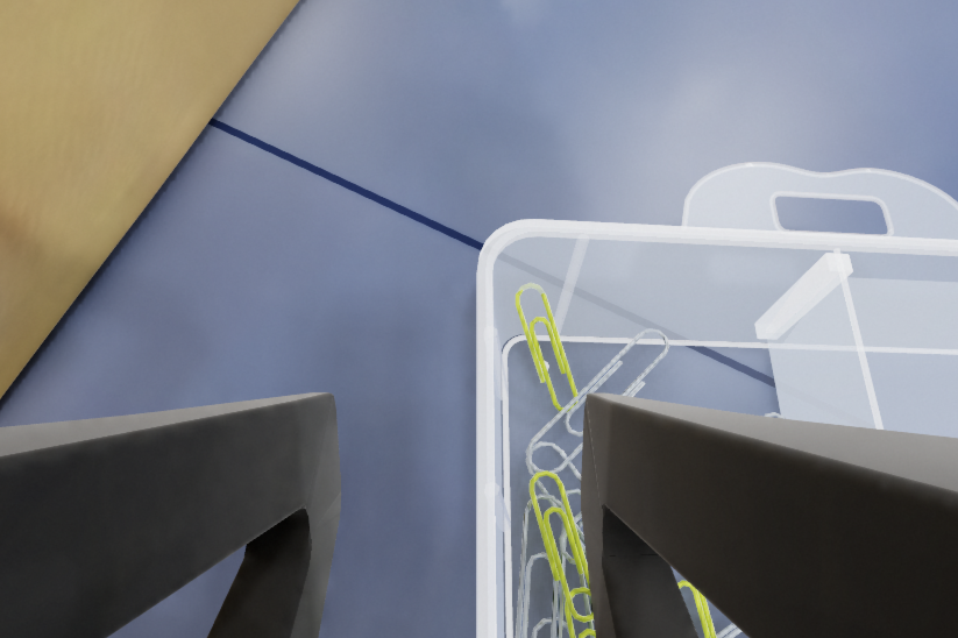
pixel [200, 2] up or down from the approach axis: Up.
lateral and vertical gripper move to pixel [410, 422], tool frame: Left by 1.4 cm, down by 3.5 cm.
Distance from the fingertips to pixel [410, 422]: 8.6 cm.
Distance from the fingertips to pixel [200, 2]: 13.4 cm.
